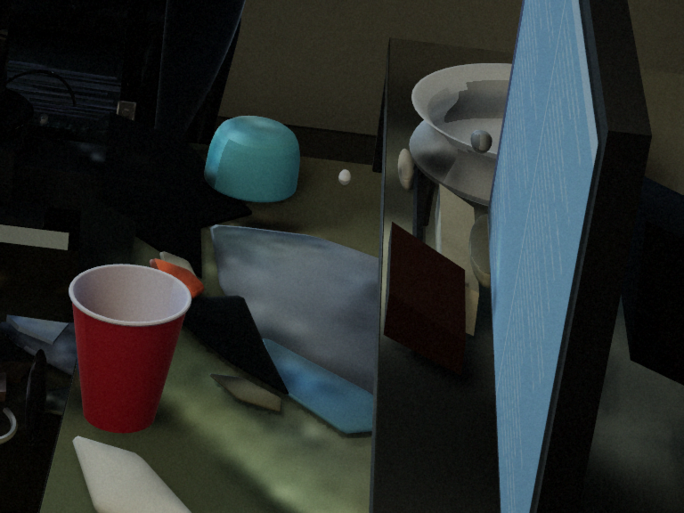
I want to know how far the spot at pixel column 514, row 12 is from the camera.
4.33 meters

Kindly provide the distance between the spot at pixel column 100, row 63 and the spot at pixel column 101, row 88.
0.07 meters

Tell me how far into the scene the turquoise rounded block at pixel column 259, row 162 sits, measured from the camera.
2.51 meters

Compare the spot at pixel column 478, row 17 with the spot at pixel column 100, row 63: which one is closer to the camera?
the spot at pixel column 100, row 63

